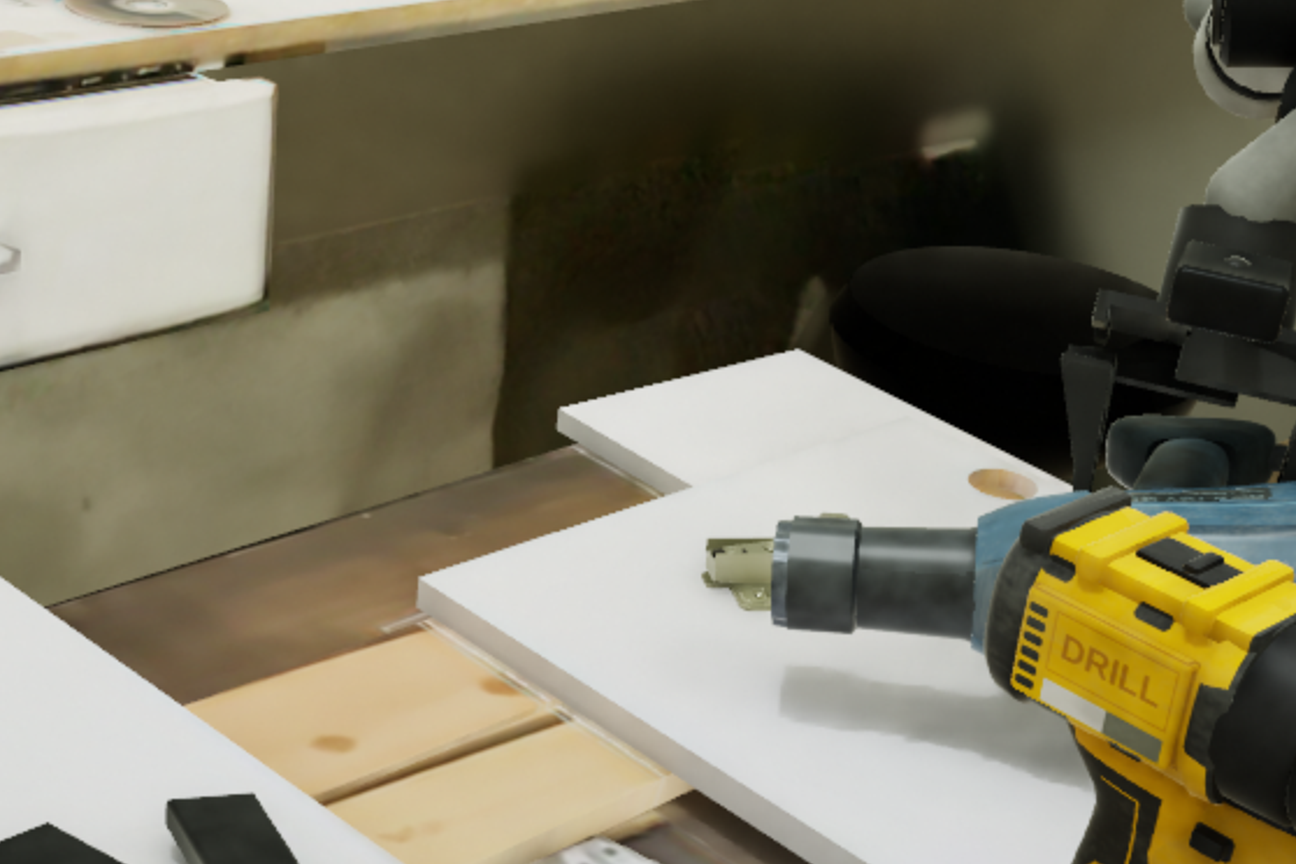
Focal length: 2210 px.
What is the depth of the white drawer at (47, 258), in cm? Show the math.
Real size ≈ 12.8 cm
Endpoints: (24, 95), (62, 357)
Size in the image = √((62 - 24)² + (357 - 95)²) = 265 px
Depth = focal length × real size / size in the image = 2210 × 12.8 / 265 = 106.7 cm
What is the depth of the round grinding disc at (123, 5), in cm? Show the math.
Real size ≈ 8.3 cm
Endpoints: (65, 5), (227, 5)
Size in the image = 227 - 65 = 162 px
Depth = focal length × real size / size in the image = 2210 × 8.3 / 162 = 113.2 cm
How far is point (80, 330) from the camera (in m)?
1.09
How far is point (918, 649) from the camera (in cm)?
95.3
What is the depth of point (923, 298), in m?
2.00
